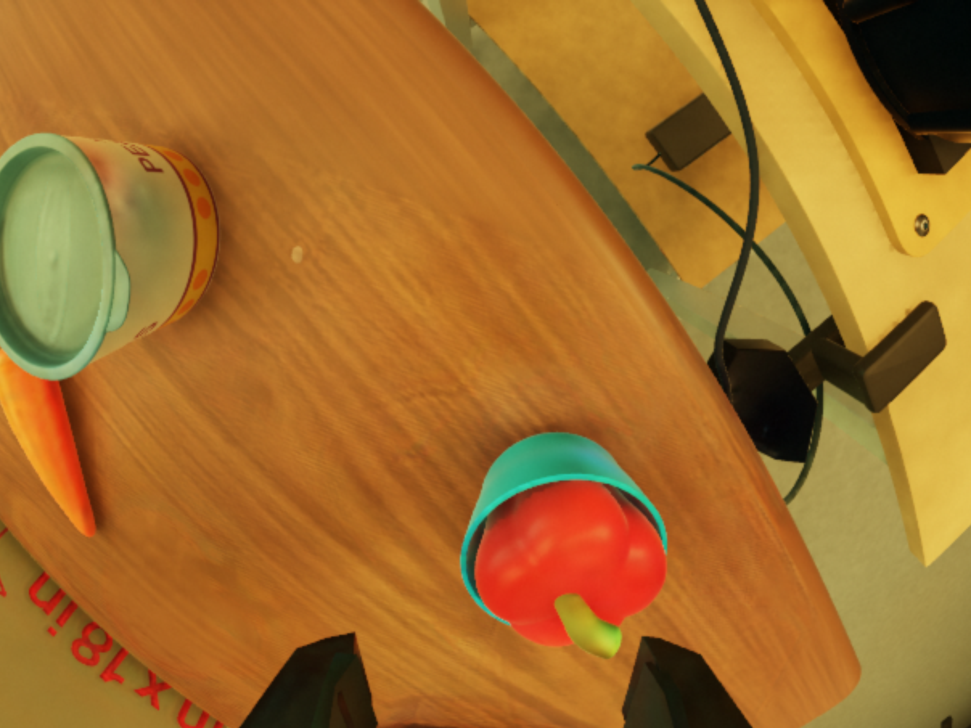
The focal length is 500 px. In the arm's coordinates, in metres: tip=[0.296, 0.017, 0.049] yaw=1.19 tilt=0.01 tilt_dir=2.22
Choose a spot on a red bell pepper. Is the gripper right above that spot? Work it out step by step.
Red bell pepper: at (594, 561)
Where the gripper would land: (496, 581)
Error right in the image ≈ 0.022 m
Error up in the image ≈ 0.007 m
Image right, in the arm's axes = (cos(yaw), sin(yaw)) = (cos(1.19), sin(1.19)) = (0.372, 0.928)
Image up, in the arm's axes = (-sin(yaw), cos(yaw)) = (-0.928, 0.372)
Move = error right × image right + error up × image up = 0.022 × (0.372, 0.928) + 0.007 × (-0.928, 0.372) = (0.002, 0.023) m
Target = tip + move = (0.296, 0.017) + (0.002, 0.023) = (0.298, 0.040) m
Length of the move = √(0.002² + 0.023²) = 0.023 m
Lined up (within 0.02 m)? 0.023 ≥ 0.02, so no
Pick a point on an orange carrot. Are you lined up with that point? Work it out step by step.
Orange carrot: at (31, 396)
Where the gripper would land: (496, 581)
Error right in the image ≈ -0.175 m
Error up in the image ≈ 0.032 m
Image right, in the arm's axes = (cos(yaw), sin(yaw)) = (cos(1.19), sin(1.19)) = (0.372, 0.928)
Image up, in the arm's axes = (-sin(yaw), cos(yaw)) = (-0.928, 0.372)
Move = error right × image right + error up × image up = -0.175 × (0.372, 0.928) + 0.032 × (-0.928, 0.372) = (-0.095, -0.150) m
Target = tip + move = (0.296, 0.017) + (-0.095, -0.150) = (0.201, -0.133) m
Length of the move = √((-0.095)² + (-0.150)²) = 0.178 m
Lined up (within 0.02 m)? 0.178 ≥ 0.02, so no
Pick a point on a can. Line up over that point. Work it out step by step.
Can: at (147, 177)
Where the gripper would land: (496, 581)
Error right in the image ≈ -0.088 m
Error up in the image ≈ 0.097 m
Image right, in the arm's axes = (cos(yaw), sin(yaw)) = (cos(1.19), sin(1.19)) = (0.372, 0.928)
Image up, in the arm's axes = (-sin(yaw), cos(yaw)) = (-0.928, 0.372)
Move = error right × image right + error up × image up = -0.088 × (0.372, 0.928) + 0.097 × (-0.928, 0.372) = (-0.123, -0.046) m
Target = tip + move = (0.296, 0.017) + (-0.123, -0.046) = (0.173, -0.029) m
Length of the move = √((-0.123)² + (-0.046)²) = 0.131 m
Lined up before moving (within 0.02 m)? 0.131 ≥ 0.02, so no
